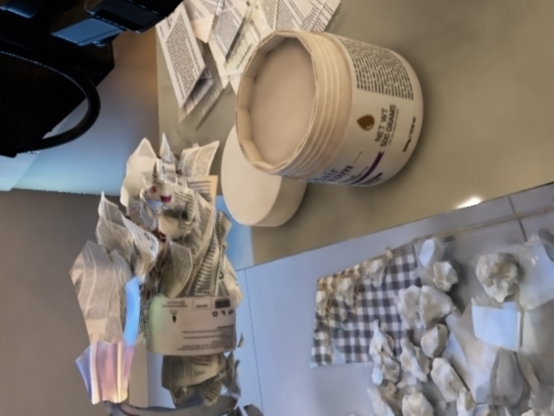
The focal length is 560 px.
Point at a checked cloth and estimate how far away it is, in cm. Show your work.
Location: (363, 289)
Edges: (359, 264), (369, 362)
Size in the image = sqrt((369 - 359)^2 + (362 - 264)^2) = 99 px
Actual size: about 23.3 cm
Distance from the camera = focal length * actual size / size in the image = 560 * 23.3 / 99 = 131.8 cm
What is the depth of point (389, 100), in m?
0.35
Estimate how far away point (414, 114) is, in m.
0.36
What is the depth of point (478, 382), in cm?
106.2
